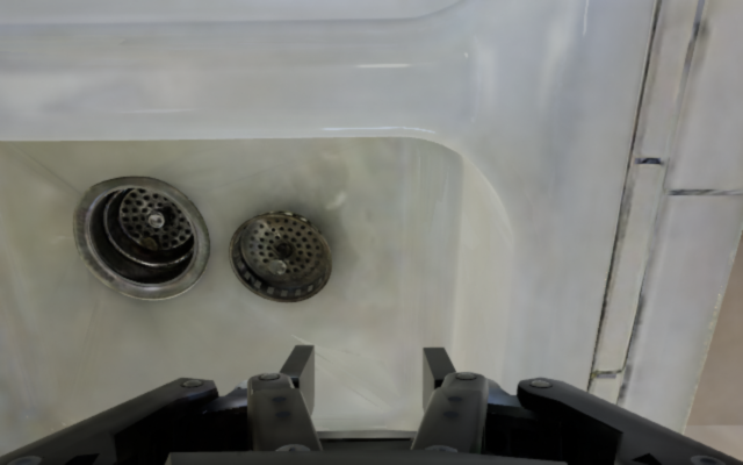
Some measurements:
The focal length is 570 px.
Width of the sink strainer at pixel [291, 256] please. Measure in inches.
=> 3.3 inches
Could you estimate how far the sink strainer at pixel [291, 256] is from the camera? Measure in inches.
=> 18.5 inches
